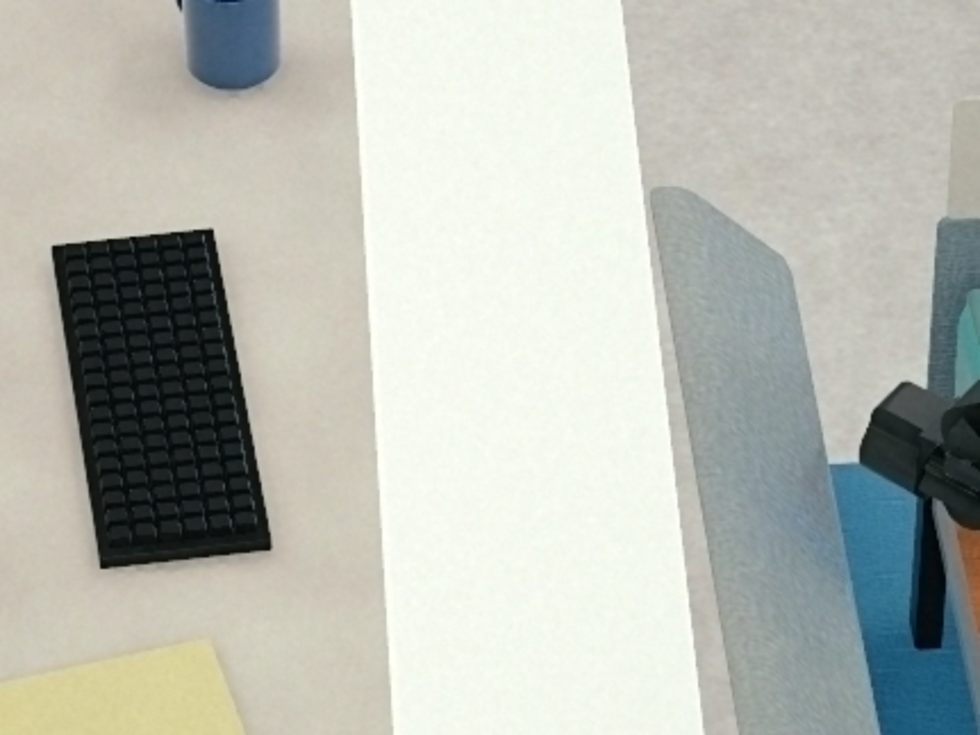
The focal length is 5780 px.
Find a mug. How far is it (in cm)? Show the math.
Position in the image: (237, 1)
Edges: (184, 26), (279, 8)
Apparent size = sqrt((279 - 184)^2 + (26 - 8)^2) = 97 px
Real size ≈ 7.9 cm
Depth = focal length * real size / apparent size = 5780 * 7.9 / 97 = 470.7 cm
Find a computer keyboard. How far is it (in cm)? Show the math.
Position in the image: (176, 458)
Edges: (75, 411), (243, 385)
Apparent size = sqrt((243 - 75)^2 + (411 - 385)^2) = 170 px
Real size ≈ 13.1 cm
Depth = focal length * real size / apparent size = 5780 * 13.1 / 170 = 445.4 cm
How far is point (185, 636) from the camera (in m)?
4.26
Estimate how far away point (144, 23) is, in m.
4.80
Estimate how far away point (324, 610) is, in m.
4.28
